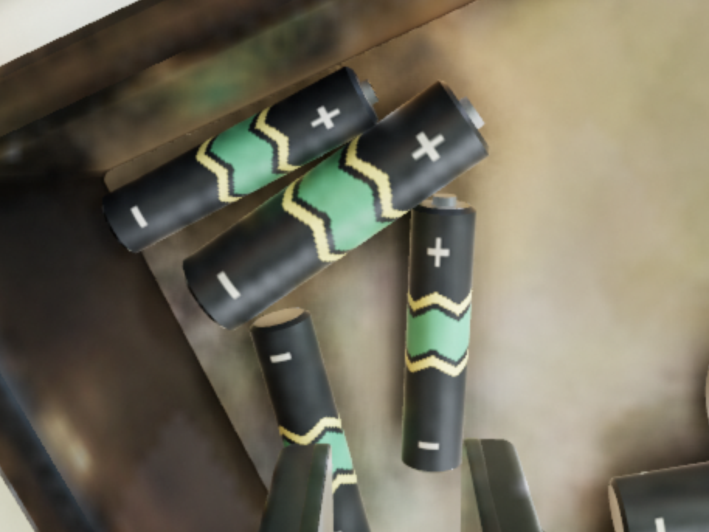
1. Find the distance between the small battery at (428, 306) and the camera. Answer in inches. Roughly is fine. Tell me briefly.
Depth: 6in.
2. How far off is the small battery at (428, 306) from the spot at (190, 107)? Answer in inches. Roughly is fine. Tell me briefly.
Estimated: 2in.
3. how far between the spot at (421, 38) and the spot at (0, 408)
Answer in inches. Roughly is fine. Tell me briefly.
Approximately 3in.
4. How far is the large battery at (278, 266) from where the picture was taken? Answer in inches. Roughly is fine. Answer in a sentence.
The camera is 6in from the large battery at (278, 266).
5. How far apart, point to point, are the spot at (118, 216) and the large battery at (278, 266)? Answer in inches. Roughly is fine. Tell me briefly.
Around 1in, point to point.
